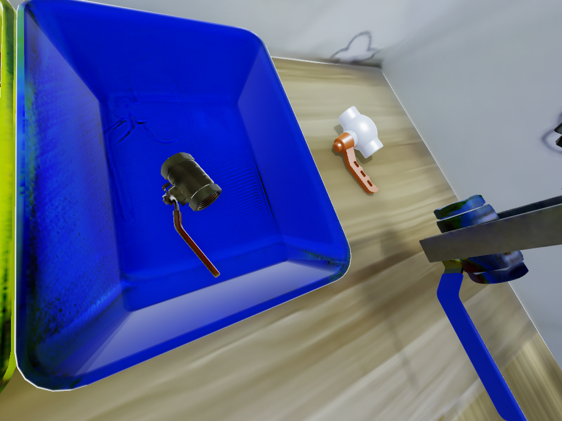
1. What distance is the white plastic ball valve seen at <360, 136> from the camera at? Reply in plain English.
I'd estimate 29.5 cm.
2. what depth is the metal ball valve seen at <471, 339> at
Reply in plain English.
15.1 cm, roughly.
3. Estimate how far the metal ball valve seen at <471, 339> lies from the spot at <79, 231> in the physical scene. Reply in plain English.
Looks like 27.7 cm.
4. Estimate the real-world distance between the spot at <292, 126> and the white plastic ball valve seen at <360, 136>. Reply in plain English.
Around 14.3 cm.
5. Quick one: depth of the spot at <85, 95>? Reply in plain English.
19.0 cm, roughly.
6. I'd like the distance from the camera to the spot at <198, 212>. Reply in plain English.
Roughly 21.1 cm from the viewpoint.
